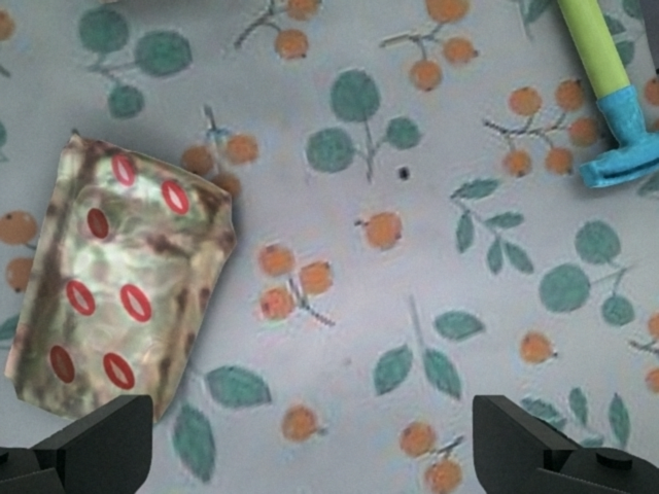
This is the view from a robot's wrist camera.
depth from camera for the gold foil packet at <151, 284>
Give it in centimetres. Use a full sentence. -> Along the camera's viewing axis, the gold foil packet at <151, 284> is 23.9 cm out.
Checking: how far is the spot at <594, 60> from the gold foil packet at <151, 284>, in centimetres? Use a full sentence. -> The Euclidean distance from the spot at <594, 60> to the gold foil packet at <151, 284> measures 31.0 cm.
what is distance of the spot at <257, 252> to the camera
Give it in centimetres. Use a full sentence. -> The spot at <257, 252> has a depth from the camera of 27.4 cm.
